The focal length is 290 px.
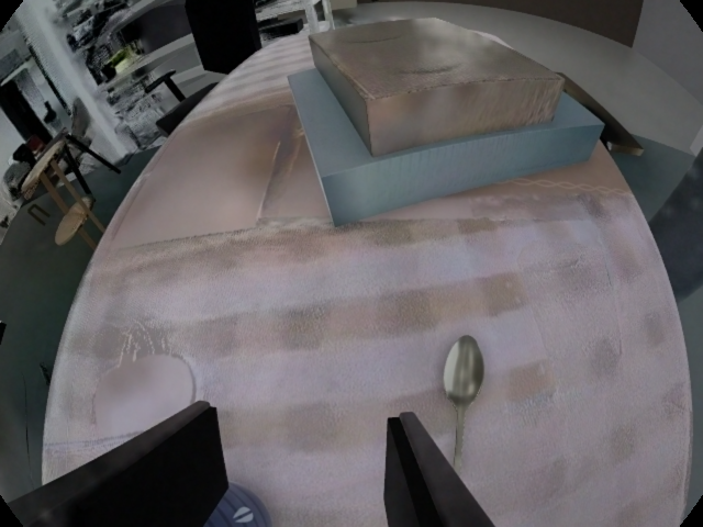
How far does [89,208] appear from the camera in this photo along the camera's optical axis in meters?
1.126

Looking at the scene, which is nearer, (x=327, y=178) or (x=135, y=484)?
(x=135, y=484)

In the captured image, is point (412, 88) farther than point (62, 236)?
No

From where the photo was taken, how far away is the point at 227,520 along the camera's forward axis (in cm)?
8.9

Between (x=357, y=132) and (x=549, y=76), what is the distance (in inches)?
7.04

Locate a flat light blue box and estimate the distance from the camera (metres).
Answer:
(572, 125), 0.206 metres

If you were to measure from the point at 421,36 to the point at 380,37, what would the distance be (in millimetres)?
43

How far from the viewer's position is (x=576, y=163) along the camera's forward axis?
254 mm

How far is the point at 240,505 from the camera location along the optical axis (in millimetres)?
109

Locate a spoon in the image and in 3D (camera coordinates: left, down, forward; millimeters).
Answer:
(461, 357), at (-70, 60, 169)

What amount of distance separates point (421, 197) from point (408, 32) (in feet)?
0.657

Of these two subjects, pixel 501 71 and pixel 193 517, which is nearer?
pixel 193 517

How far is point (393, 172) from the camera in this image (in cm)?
21.0

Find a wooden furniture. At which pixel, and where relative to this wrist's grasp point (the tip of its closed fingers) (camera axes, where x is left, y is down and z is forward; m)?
(65,226), offset (1.670, -0.269, 1.037)

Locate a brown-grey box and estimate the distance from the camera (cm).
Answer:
(368,73), 18.5 cm

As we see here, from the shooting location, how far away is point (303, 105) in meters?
0.261

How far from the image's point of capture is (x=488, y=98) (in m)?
0.176

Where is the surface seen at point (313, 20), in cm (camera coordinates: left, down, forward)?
(22.0, -140.9, 125.5)

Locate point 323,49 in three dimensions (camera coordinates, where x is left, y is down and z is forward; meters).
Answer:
(0.028, -0.215, 0.236)

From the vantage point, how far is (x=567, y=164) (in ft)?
0.826

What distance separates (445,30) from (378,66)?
6.15 inches
